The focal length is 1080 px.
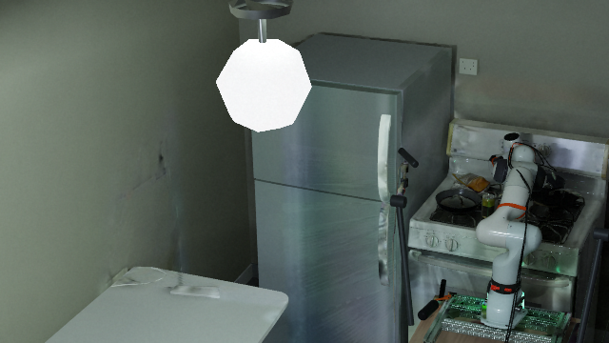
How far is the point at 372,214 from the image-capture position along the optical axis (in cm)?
482.2

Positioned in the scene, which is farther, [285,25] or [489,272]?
[285,25]

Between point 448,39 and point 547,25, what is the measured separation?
490 mm

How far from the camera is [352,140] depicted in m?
4.718

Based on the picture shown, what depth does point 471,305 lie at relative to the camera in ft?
14.717

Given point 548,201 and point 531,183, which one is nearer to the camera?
point 531,183

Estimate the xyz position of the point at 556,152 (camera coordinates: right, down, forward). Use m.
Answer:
(1.168, -0.086, 5.019)

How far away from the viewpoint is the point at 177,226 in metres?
5.348

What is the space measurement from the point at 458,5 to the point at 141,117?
5.272ft

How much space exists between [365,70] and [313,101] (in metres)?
0.311

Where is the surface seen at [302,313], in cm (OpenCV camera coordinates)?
(-1.1, 68.4, 519.6)

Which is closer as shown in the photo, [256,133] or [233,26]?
[256,133]

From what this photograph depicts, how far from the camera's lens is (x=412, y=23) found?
532.4cm

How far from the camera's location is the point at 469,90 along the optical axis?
533.4cm

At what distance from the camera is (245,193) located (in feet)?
19.969

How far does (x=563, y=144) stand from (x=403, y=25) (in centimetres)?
98.8

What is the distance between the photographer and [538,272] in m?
4.683
